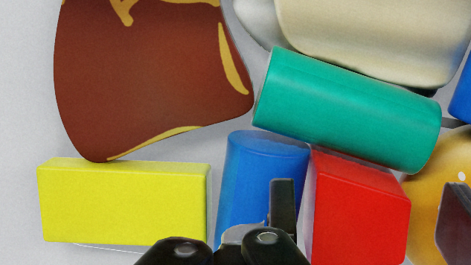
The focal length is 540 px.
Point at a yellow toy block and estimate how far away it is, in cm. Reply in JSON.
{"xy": [139, 191], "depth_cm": 19.3}
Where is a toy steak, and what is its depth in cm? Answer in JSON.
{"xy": [152, 14], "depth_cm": 17.7}
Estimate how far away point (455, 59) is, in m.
0.187
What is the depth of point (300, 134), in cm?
18.0
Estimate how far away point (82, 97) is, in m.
0.186
